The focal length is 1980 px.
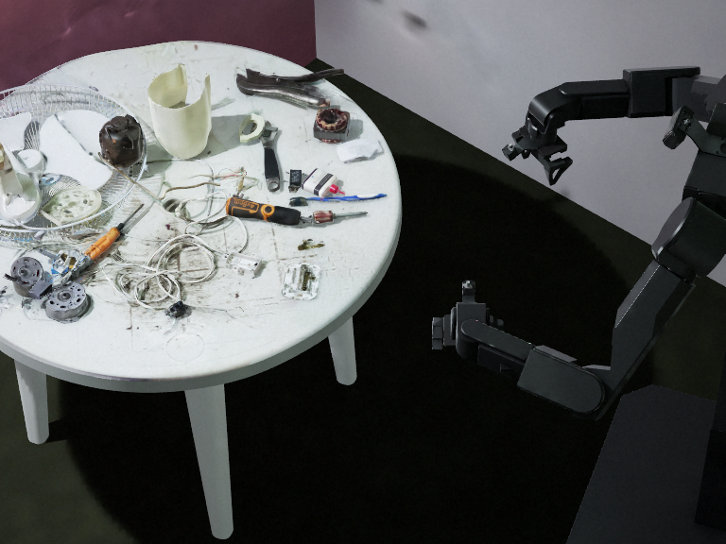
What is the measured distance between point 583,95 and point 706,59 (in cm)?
76.9

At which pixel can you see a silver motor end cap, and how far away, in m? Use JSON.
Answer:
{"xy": [63, 300], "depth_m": 4.363}

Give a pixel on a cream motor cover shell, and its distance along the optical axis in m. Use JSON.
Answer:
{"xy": [184, 141], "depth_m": 4.648}

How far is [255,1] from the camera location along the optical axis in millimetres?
5730

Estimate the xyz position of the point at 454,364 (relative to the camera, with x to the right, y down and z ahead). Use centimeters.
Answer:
(24.3, 24.6, 527.2)

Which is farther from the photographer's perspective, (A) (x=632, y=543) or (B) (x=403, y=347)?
(B) (x=403, y=347)

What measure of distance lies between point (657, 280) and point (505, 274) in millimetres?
1730

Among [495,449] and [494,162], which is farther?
[494,162]

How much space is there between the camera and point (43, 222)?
4.549 m

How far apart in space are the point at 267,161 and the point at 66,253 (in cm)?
53.8

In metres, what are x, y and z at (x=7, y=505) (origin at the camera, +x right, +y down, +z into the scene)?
(-0.896, 0.589, 4.978)

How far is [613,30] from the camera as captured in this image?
5153mm

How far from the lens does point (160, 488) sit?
5.006 m

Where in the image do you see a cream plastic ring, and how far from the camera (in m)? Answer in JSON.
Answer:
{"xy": [256, 135], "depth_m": 4.728}

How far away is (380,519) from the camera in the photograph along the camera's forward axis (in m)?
4.928

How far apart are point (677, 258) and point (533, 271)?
1.747 m

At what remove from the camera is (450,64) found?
18.700 feet

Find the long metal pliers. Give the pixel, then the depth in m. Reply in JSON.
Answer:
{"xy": [282, 87], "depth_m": 4.856}

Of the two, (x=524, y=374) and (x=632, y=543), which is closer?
(x=524, y=374)

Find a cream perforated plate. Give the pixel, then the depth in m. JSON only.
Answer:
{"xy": [51, 207], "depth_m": 4.536}

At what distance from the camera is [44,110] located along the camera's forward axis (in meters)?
4.800

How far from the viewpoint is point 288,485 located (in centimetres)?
500.5
